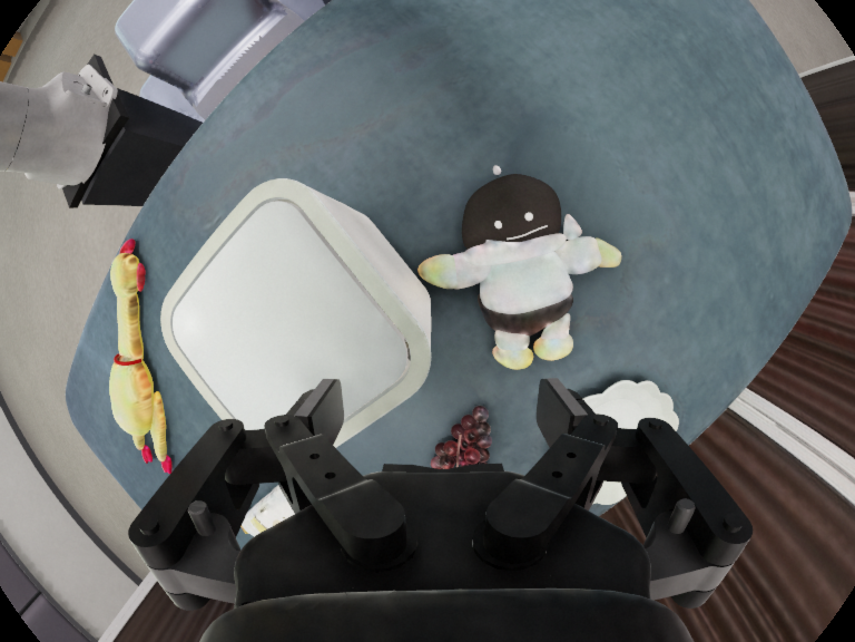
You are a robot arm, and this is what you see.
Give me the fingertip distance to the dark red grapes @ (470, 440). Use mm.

The gap from the gripper tips to the dark red grapes @ (470, 440) is around 211 millimeters.

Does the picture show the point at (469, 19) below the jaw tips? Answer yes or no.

No.

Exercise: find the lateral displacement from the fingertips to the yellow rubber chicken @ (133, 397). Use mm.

The lateral offset of the yellow rubber chicken @ (133, 397) from the gripper fingertips is 383 millimeters to the left.

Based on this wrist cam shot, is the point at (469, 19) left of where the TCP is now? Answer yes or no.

No.

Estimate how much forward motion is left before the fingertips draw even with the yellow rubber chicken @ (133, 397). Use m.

Ignoring sideways offset, the yellow rubber chicken @ (133, 397) is ahead of the fingertips along the gripper's pointing direction by 0.143 meters.

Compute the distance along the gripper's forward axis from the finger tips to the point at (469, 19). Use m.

The fingertips would draw even with the point at (469, 19) after a forward move of 0.185 meters.

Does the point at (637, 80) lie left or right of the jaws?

The point at (637, 80) lies to the gripper's right.

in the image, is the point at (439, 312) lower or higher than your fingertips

The point at (439, 312) is higher in the image.

